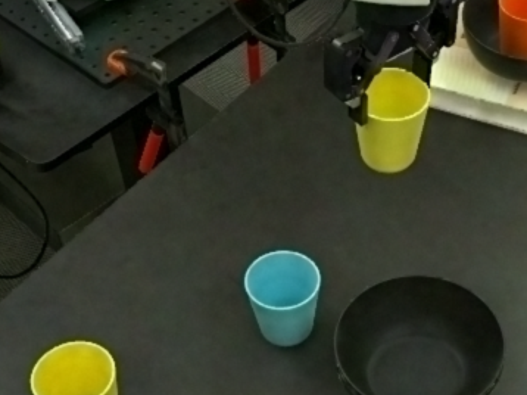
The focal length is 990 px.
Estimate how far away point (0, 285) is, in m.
2.01
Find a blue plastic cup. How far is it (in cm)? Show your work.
Location: (281, 320)
Edge pixels: (271, 252), (304, 340)
Size in pixels = sqrt((304 - 271)^2 + (340 - 252)^2) = 94 px
Real size ≈ 10.1 cm
Distance = focal length * real size / size in pixels = 990 * 10.1 / 94 = 106.4 cm
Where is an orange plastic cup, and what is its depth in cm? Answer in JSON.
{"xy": [518, 11], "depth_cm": 128.7}
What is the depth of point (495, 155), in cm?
125.8
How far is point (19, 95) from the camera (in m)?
1.26
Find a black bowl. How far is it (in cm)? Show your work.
Location: (442, 350)
Edge pixels: (334, 347), (506, 347)
Size in pixels = 506 - 334 = 172 px
Real size ≈ 17.3 cm
Distance = focal length * real size / size in pixels = 990 * 17.3 / 172 = 99.6 cm
